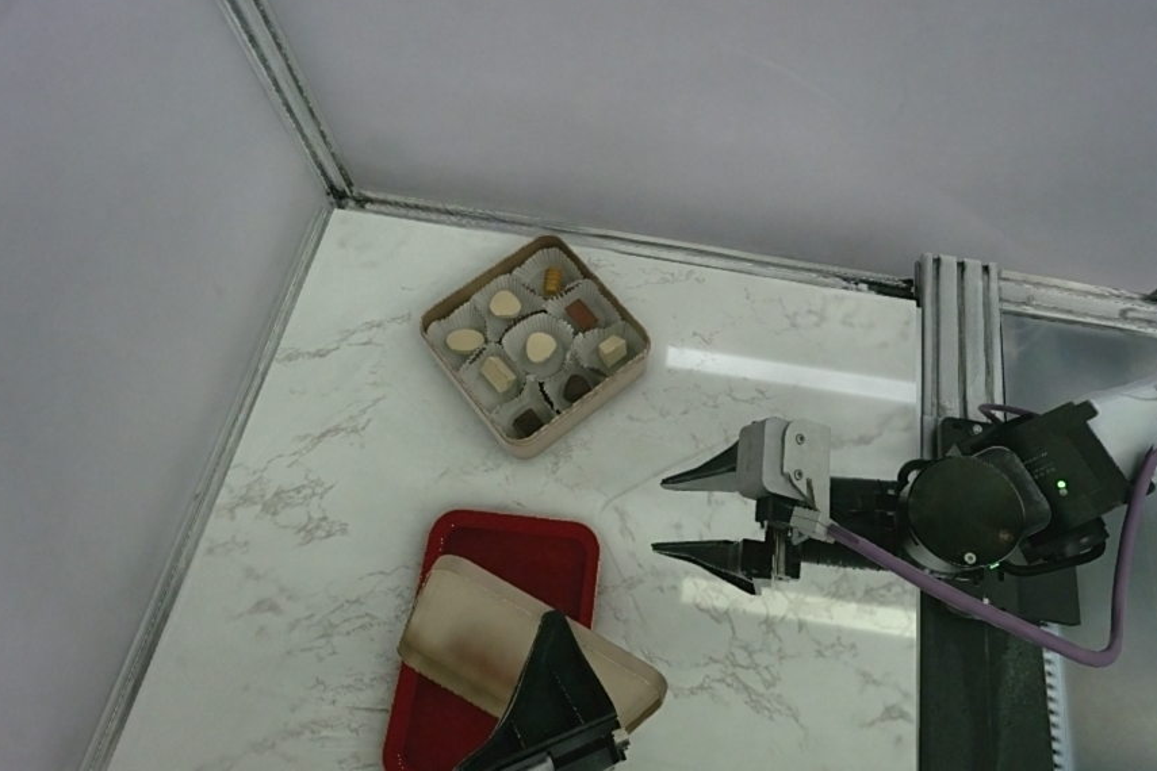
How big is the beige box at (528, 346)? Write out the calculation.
Actual size ≈ 19.7 cm
Opposite edges: (464, 397), (606, 286)
Size in the image = √((606 − 464)² + (397 − 286)²) = 180 px
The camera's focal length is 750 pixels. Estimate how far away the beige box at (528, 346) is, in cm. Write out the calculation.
Distance from the camera = focal length × actual size ÷ size in the image = 750 × 19.7 ÷ 180 = 82.1 cm
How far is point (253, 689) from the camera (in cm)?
68.5
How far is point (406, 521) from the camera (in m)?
0.754
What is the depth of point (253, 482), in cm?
76.4
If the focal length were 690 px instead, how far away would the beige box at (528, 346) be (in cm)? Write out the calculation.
Distance from the camera = focal length × actual size ÷ size in the image = 690 × 19.7 ÷ 180 = 75.5 cm
